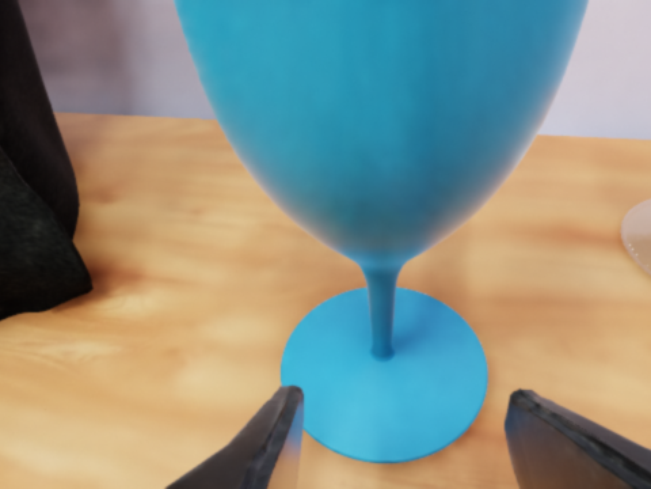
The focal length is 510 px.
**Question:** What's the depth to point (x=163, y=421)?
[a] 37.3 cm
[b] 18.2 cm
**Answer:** [b]

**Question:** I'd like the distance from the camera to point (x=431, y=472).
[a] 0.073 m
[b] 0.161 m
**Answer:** [b]

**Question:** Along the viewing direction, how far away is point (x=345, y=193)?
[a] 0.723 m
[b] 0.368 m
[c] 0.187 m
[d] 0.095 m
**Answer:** [d]

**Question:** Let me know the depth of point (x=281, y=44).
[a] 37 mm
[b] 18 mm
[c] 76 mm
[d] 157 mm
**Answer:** [c]

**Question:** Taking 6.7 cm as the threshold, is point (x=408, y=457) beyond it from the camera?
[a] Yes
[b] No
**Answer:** [a]

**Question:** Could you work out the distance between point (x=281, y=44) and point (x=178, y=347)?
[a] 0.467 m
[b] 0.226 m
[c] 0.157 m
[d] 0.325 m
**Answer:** [c]

